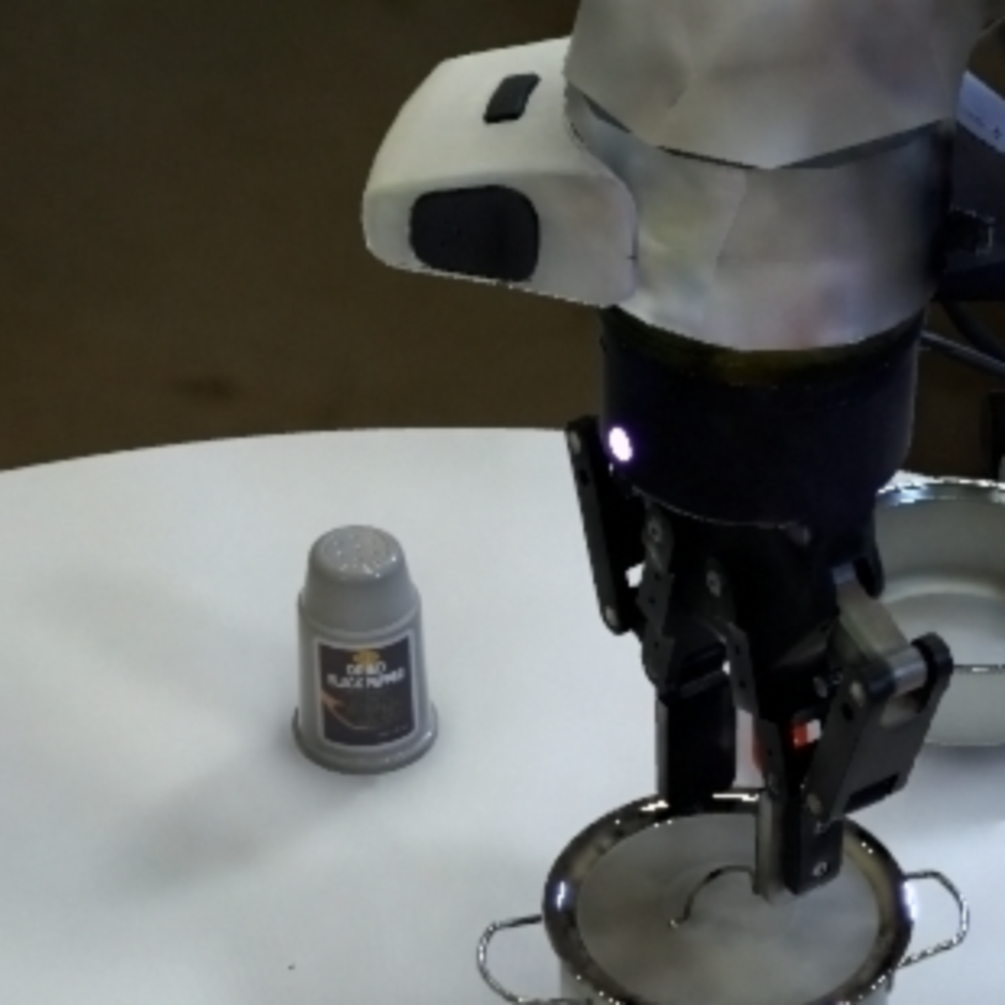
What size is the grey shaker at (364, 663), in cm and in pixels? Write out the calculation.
Real span: about 7.7 cm
Endpoints: (364, 525), (364, 774)
Span in the image = 774 - 525 = 249 px
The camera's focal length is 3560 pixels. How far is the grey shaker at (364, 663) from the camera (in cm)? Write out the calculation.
Distance from the camera = focal length * real span / span in the image = 3560 * 7.7 / 249 = 110.1 cm
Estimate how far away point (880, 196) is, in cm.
77.1
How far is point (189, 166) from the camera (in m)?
2.720
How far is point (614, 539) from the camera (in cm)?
91.1
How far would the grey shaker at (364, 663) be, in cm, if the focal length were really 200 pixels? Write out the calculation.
Distance from the camera = focal length * real span / span in the image = 200 * 7.7 / 249 = 6.2 cm
